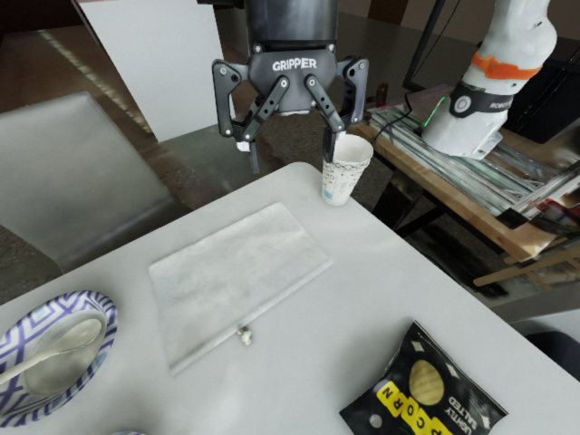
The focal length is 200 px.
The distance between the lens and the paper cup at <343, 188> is 400 millimetres.
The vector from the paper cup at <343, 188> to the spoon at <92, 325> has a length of 472 millimetres.
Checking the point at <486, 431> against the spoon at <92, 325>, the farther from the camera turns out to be the spoon at <92, 325>.
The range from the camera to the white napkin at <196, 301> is 331 millimetres.
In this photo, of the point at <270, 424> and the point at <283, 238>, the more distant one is the point at <283, 238>.
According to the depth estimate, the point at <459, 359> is 290 millimetres from the camera.
